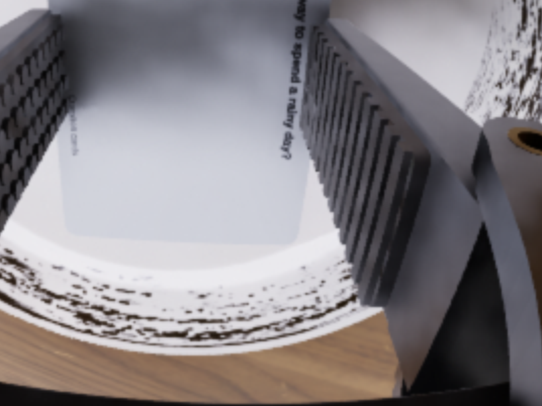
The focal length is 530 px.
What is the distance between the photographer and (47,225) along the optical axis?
0.176m

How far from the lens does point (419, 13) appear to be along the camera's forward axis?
148 mm

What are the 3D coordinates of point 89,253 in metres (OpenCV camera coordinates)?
(-0.065, 0.020, 0.184)

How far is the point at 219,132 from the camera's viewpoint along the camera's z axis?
108 millimetres

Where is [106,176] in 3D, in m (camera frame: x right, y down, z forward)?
(-0.036, -0.005, 0.111)

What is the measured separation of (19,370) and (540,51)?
0.850ft

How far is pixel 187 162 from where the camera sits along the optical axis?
0.111 m

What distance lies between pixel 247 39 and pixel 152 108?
2.4cm

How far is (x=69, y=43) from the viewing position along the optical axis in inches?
3.68

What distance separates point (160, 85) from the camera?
10.1 cm

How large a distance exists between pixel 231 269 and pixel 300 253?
2.6 centimetres

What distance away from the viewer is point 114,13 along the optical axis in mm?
91

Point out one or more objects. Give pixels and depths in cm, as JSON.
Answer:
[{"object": "white card", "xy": [183, 134], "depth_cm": 10.7}]

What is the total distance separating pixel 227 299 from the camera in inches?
7.75
